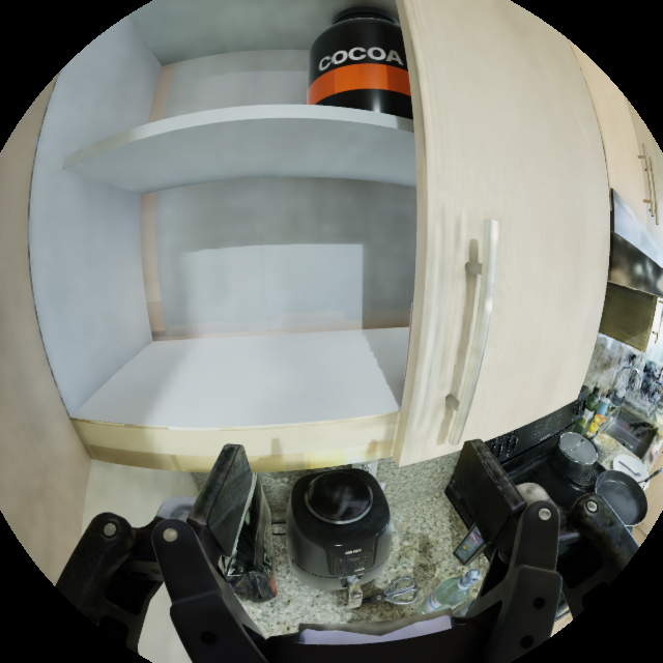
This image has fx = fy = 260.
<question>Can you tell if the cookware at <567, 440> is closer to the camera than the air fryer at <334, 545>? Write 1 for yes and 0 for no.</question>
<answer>0</answer>
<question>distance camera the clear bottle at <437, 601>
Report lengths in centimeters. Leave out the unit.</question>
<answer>29.8</answer>
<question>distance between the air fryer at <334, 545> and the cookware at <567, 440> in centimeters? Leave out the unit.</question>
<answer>102.2</answer>
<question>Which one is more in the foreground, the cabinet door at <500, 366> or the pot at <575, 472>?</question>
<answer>cabinet door</answer>
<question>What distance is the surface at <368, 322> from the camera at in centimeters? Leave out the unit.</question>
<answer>51.6</answer>
